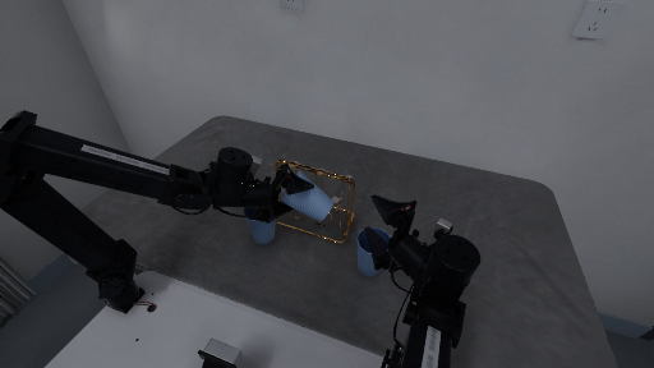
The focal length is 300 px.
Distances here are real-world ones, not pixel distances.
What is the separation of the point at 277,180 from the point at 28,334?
5.179ft

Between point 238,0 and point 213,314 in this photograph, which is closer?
point 213,314

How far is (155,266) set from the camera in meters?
0.74

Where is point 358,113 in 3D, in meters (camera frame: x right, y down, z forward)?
(0.123, -0.279, 1.163)

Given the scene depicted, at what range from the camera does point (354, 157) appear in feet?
3.76

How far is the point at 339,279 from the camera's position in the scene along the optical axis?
0.74 m

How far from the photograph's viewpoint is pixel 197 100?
1.38 meters

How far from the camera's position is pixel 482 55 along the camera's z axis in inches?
36.08

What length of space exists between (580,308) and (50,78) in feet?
6.76

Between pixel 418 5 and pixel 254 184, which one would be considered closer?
pixel 254 184

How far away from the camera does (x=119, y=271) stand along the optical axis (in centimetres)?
57.7

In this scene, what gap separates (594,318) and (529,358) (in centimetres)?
21.7

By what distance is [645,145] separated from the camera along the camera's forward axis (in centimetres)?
92.4

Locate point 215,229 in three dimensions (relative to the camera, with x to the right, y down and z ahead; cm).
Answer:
(-31.9, 12.9, 84.4)

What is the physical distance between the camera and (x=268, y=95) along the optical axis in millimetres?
1240

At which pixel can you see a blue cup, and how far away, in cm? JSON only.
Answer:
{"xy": [316, 210], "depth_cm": 65.5}

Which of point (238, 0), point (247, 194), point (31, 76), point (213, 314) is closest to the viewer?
point (247, 194)

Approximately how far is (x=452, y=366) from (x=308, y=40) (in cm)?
104.0
